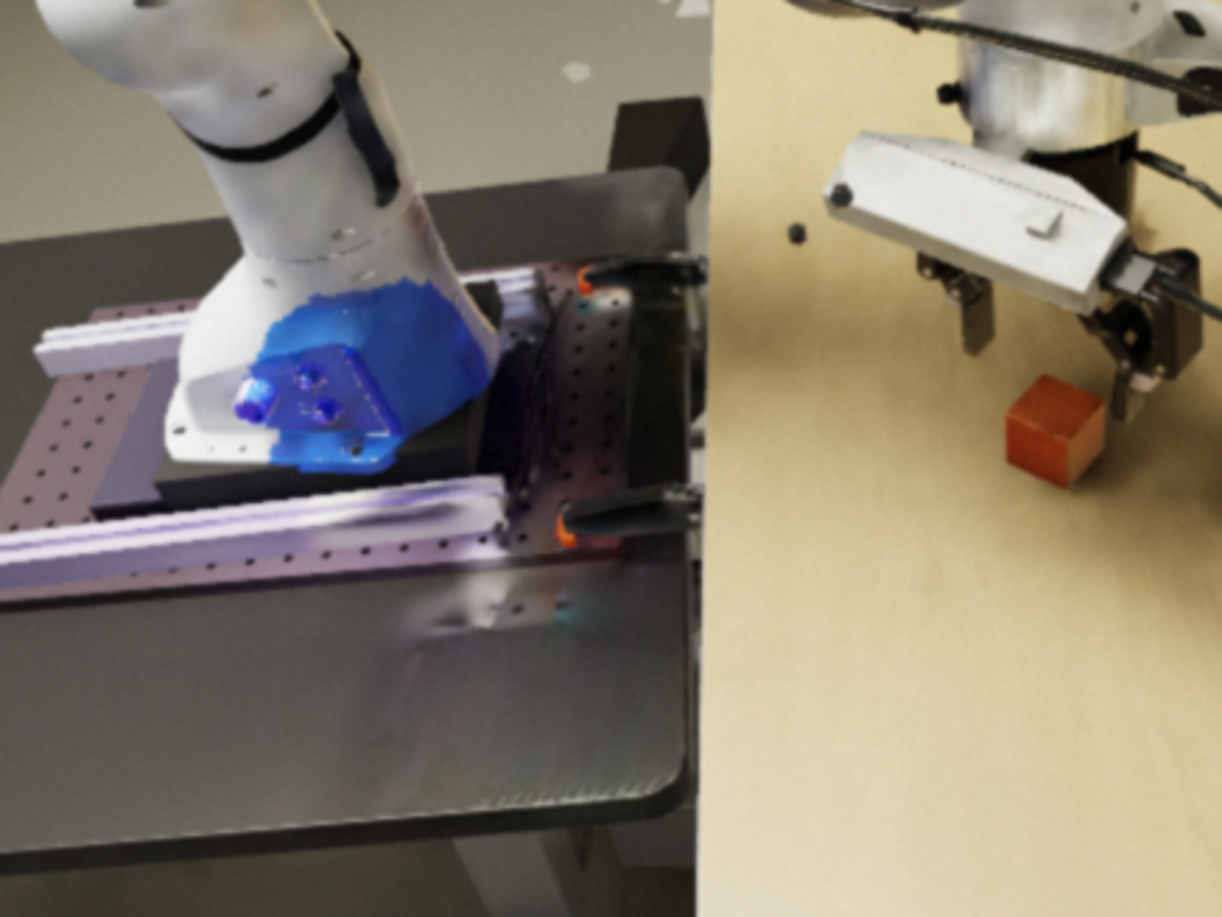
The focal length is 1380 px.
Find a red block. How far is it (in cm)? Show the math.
Pixel: (1058, 443)
Edge pixels: (1032, 474), (1076, 385)
Size in pixels = √((1076 − 1032)² + (474 − 385)²) = 99 px
Physical size ≈ 5.4 cm
Distance = focal length × physical size ÷ size in pixels = 1380 × 5.4 ÷ 99 = 75.3 cm
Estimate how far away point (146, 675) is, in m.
0.840
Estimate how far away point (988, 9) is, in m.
0.566
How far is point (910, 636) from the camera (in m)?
0.688
